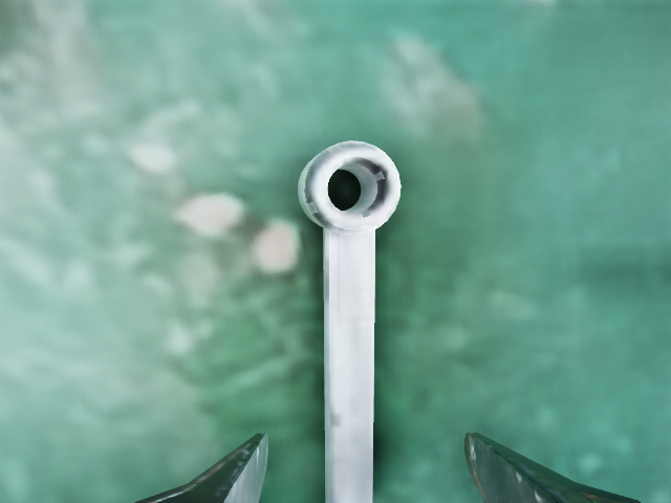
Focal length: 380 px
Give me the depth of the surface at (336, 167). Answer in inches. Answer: 3.0 inches
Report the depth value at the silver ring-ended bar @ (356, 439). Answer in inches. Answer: 3.4 inches
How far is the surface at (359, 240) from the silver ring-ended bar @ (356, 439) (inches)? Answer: 1.8 inches
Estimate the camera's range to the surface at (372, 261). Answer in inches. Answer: 3.2 inches
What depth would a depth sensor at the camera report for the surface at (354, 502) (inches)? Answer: 3.5 inches
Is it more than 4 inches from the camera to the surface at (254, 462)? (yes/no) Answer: no
